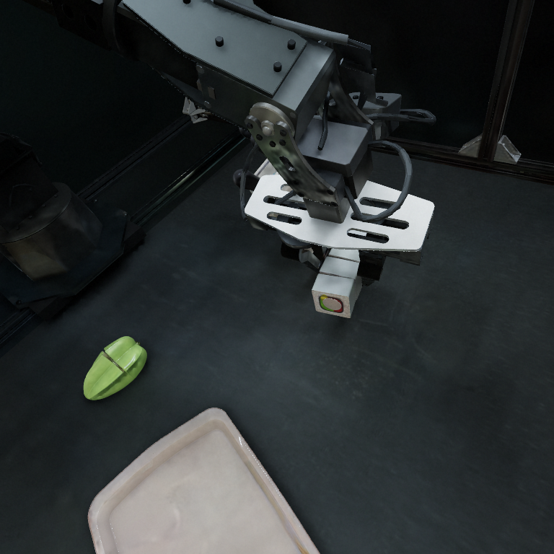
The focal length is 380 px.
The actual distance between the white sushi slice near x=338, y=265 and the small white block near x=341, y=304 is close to 4 centimeters.
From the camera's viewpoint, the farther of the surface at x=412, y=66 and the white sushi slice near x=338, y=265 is the surface at x=412, y=66.
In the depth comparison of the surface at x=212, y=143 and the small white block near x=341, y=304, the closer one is the small white block near x=341, y=304.
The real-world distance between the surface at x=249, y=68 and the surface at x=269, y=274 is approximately 33 centimeters.
